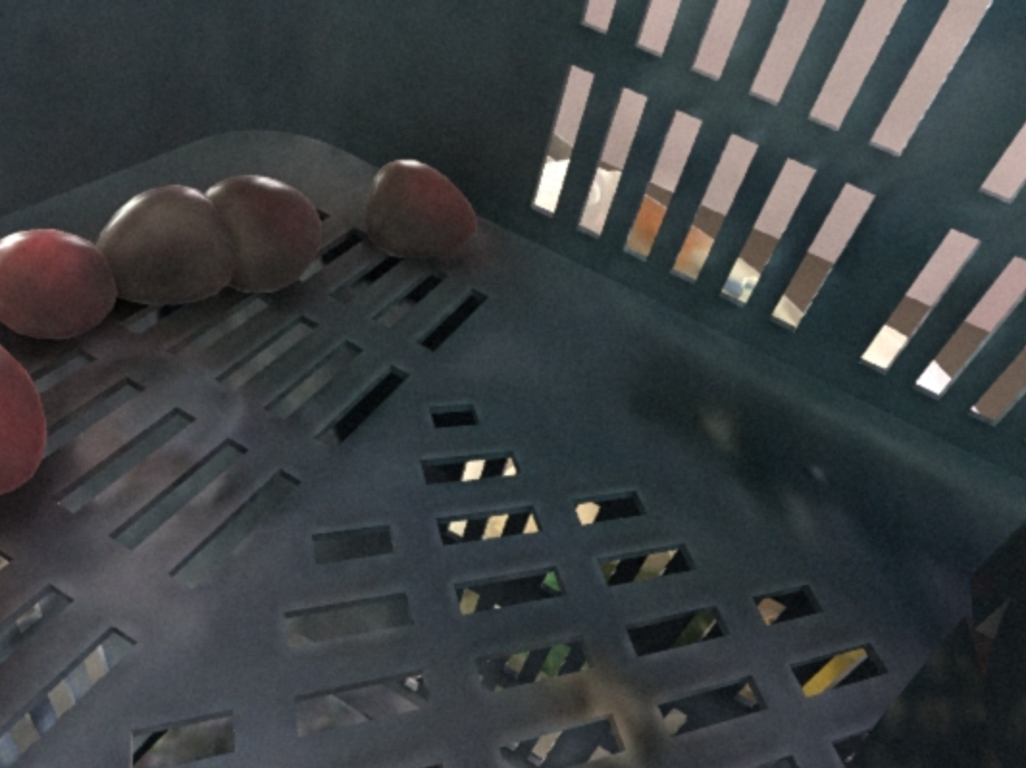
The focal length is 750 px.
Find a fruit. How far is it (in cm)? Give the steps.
Position in the image: (166, 230)
Endpoints: (143, 192), (187, 302)
Apparent span = √((187 − 143)² + (302 − 192)²) = 118 px
True span ≈ 2.4 cm
Distance from the camera = focal length × true span / apparent span = 750 × 2.4 / 118 = 15.3 cm
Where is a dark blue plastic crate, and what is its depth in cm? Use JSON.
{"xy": [609, 405], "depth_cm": 18.1}
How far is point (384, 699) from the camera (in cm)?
40.8
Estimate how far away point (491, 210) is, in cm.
22.2
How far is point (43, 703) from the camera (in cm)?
27.3
